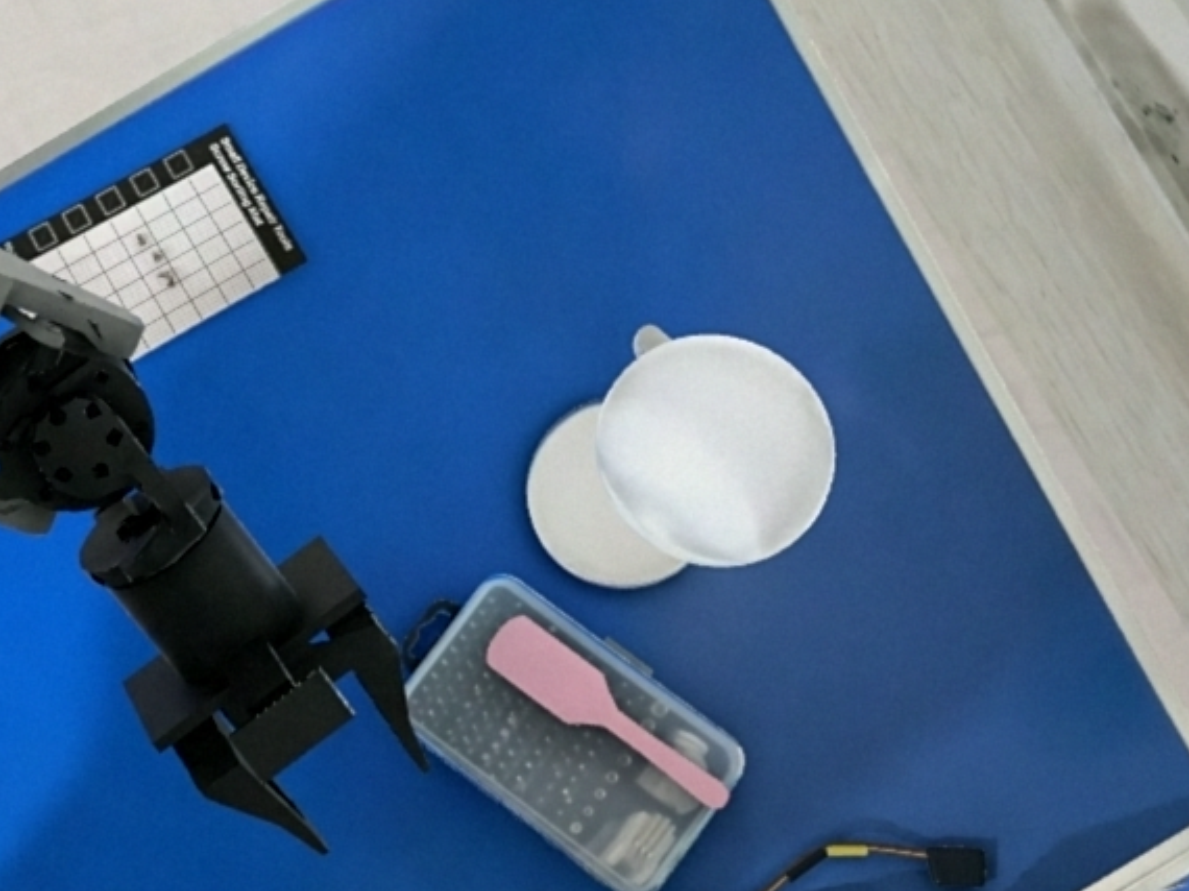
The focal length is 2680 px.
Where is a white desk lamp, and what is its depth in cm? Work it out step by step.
Location: (733, 418)
Endpoints: (602, 398), (773, 553)
Size in the image = sqrt((773 - 602)^2 + (553 - 398)^2) = 231 px
True size: about 9.8 cm
Depth = focal length * true size / size in the image = 2680 * 9.8 / 231 = 113.7 cm
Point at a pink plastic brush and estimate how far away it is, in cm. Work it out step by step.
Location: (545, 679)
Endpoints: (496, 633), (725, 802)
Size in the image = sqrt((725 - 496)^2 + (802 - 633)^2) = 285 px
True size: about 13.7 cm
Depth = focal length * true size / size in the image = 2680 * 13.7 / 285 = 128.8 cm
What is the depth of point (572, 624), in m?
1.311
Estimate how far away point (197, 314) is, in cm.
138.6
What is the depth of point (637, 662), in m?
1.319
